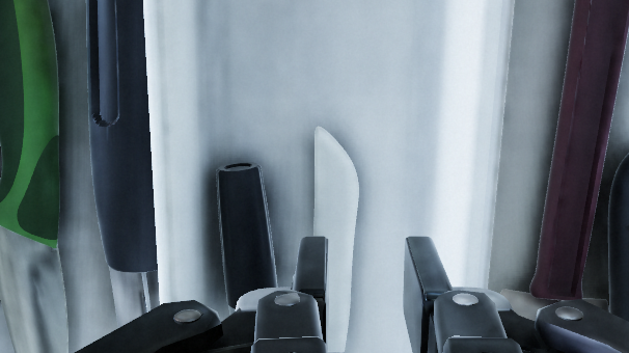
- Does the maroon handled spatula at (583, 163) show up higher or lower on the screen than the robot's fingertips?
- higher
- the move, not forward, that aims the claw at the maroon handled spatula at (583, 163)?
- right 8cm, then up 1cm
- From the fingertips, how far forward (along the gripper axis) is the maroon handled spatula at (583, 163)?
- about 7cm
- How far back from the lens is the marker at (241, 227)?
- about 23cm
